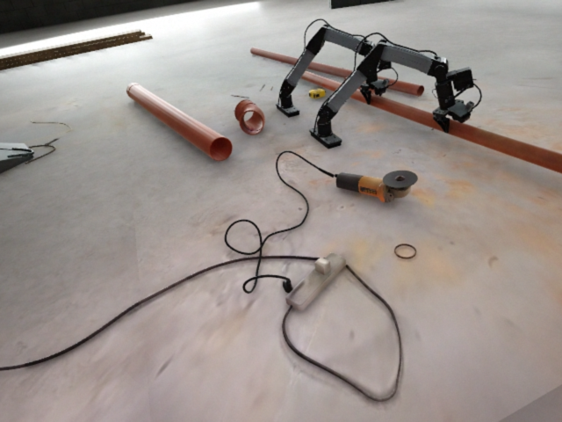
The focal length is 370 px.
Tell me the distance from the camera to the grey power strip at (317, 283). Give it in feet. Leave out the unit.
3.0
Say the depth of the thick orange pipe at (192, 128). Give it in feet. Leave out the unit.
5.6
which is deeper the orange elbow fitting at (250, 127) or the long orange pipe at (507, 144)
orange elbow fitting
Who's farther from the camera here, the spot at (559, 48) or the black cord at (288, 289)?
spot at (559, 48)
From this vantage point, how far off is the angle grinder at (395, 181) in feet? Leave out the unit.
3.7
